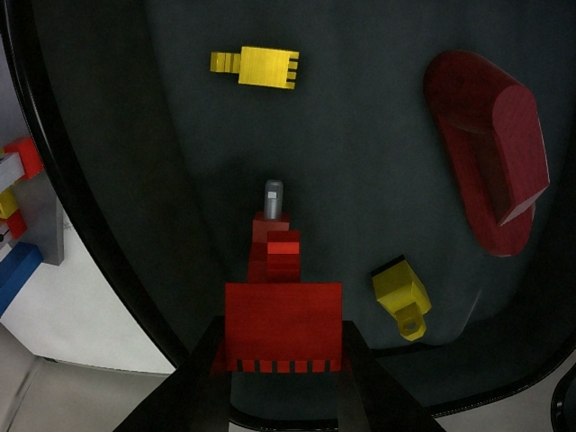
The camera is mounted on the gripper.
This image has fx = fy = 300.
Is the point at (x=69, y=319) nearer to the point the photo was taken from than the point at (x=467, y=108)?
no
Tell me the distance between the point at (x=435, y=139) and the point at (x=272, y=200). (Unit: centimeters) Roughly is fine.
12cm
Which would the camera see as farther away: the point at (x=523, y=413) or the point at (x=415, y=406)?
the point at (x=523, y=413)
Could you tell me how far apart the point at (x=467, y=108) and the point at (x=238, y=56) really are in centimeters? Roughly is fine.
13cm
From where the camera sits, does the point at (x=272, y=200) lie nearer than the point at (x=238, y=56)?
no
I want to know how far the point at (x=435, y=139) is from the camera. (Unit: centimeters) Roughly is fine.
19cm
